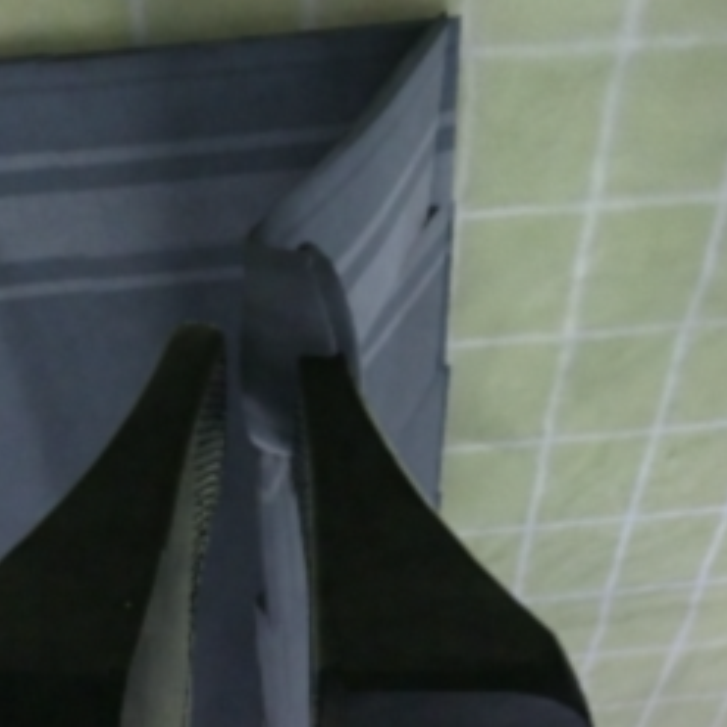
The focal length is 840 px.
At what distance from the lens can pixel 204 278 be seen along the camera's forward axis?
228mm

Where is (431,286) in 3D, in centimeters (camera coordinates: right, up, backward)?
(1.8, 2.2, -23.1)

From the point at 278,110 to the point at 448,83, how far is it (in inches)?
1.67

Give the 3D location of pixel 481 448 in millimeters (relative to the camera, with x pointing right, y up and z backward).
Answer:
(40, -28, -301)

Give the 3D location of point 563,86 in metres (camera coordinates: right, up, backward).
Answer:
(0.051, 0.072, -0.213)

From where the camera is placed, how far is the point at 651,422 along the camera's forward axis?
30.5 cm

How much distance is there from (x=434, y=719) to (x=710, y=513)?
0.981 feet

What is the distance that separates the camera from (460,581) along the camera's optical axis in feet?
0.286

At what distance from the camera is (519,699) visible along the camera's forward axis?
75 mm

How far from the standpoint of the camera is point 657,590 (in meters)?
0.377

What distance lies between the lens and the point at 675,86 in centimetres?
21.8

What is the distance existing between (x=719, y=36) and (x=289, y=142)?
112 mm

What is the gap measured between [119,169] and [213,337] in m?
0.094

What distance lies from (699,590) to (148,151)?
0.302 m

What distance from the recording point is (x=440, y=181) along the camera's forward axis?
21.9 centimetres

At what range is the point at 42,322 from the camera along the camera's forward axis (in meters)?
0.229

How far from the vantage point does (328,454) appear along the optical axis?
0.106 metres

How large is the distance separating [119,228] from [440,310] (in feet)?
0.310

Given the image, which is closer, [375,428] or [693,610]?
[375,428]
